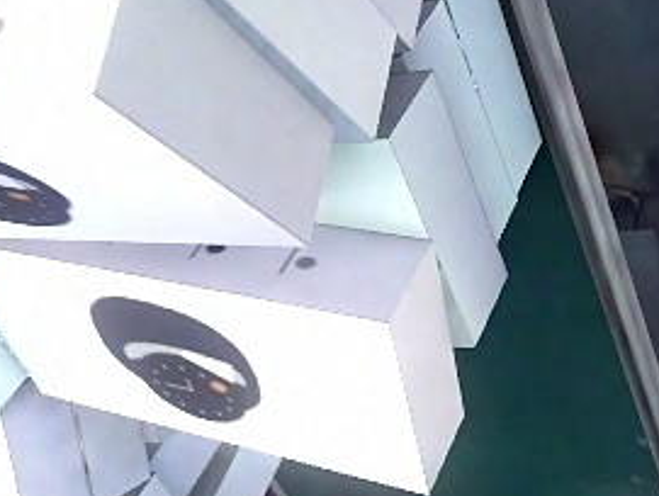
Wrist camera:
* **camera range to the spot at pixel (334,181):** 27.7 cm.
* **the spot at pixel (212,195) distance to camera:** 22.0 cm.
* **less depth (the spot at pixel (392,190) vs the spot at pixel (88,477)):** The spot at pixel (392,190).
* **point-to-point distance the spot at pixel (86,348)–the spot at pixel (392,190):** 13.0 cm.
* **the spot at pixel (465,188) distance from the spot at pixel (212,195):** 10.2 cm.
